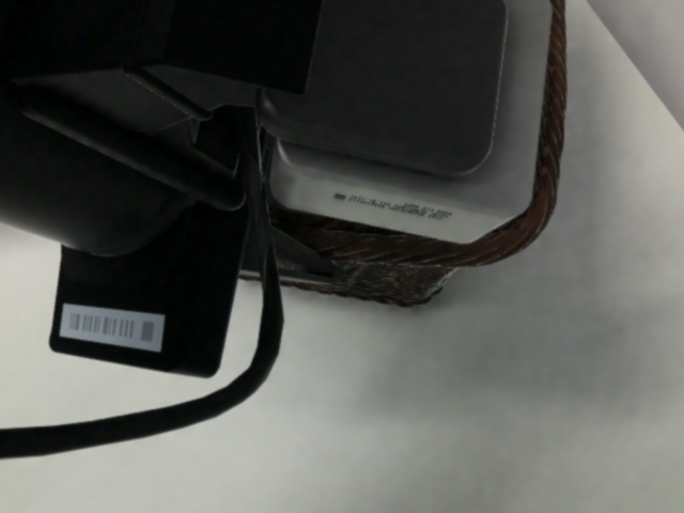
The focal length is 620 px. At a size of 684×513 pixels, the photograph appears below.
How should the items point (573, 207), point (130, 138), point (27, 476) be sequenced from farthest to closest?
point (573, 207), point (27, 476), point (130, 138)

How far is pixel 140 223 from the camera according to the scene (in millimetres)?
141

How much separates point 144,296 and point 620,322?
10.12 inches

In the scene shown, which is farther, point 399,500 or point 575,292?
point 575,292

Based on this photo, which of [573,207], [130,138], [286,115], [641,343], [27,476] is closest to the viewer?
[286,115]

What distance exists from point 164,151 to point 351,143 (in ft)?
0.16

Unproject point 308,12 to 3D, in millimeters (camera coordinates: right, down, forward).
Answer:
(-5, -36, 91)

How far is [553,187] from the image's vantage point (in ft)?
0.76

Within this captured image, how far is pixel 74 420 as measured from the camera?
27.9 cm

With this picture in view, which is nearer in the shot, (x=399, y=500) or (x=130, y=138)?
(x=130, y=138)

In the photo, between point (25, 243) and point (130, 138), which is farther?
point (25, 243)

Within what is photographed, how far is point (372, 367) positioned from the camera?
30.0 centimetres

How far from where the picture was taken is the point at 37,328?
11.90 inches

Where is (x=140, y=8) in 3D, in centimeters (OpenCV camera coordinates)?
(-3.0, -3.6, 9.2)

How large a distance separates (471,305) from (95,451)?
0.19 meters

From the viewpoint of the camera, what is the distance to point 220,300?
15.3 centimetres

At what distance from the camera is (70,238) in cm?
14.1

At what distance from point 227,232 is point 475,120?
3.10 inches

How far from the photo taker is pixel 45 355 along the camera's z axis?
295 mm

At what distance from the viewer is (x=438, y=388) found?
0.969 ft

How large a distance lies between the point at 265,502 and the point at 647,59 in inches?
14.89

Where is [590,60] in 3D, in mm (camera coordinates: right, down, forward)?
(173, -137, 430)

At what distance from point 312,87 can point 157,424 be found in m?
0.06
